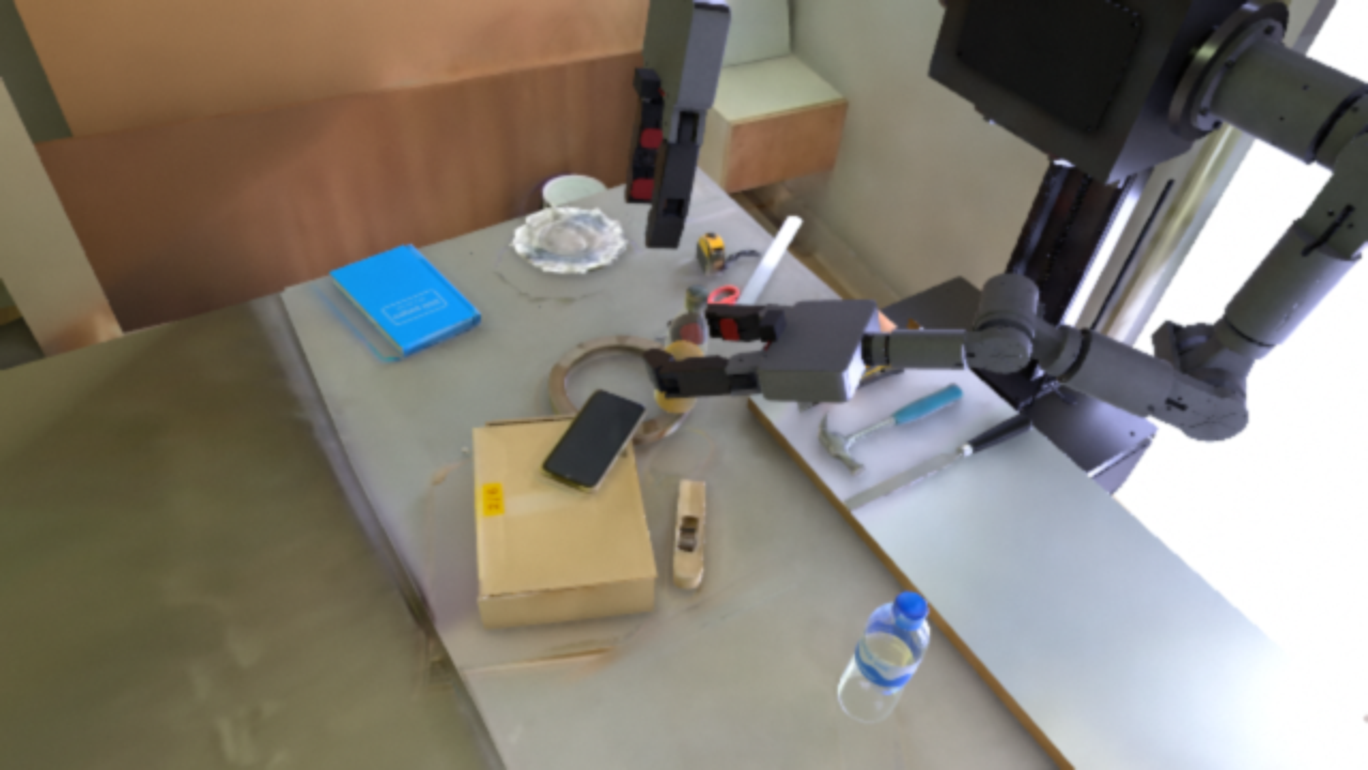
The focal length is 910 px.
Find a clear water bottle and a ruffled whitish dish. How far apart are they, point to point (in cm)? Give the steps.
Clear water bottle: at (875, 657), depth ~ 91.3 cm
Ruffled whitish dish: at (561, 229), depth ~ 160.1 cm
Offset across the image ~ 68.5 cm
Depth offset = 160.1 - 91.3 = 68.8 cm
Total distance = sqrt(offset across the image**2 + depth offset**2) = sqrt(68.5**2 + 68.8**2) = 97.1 cm
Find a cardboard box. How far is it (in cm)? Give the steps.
Position in the image: (524, 555)
Edge pixels: (477, 525), (644, 513)
Size in the image = sqrt((644 - 477)**2 + (525 - 513)**2) = 167 px
Real size ~ 20.0 cm
Depth = focal length * real size / size in the image = 910 * 20.0 / 167 = 109.0 cm
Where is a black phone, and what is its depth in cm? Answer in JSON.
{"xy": [610, 433], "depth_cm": 117.9}
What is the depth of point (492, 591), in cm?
101.1
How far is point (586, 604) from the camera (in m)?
1.05
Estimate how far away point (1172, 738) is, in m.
1.00
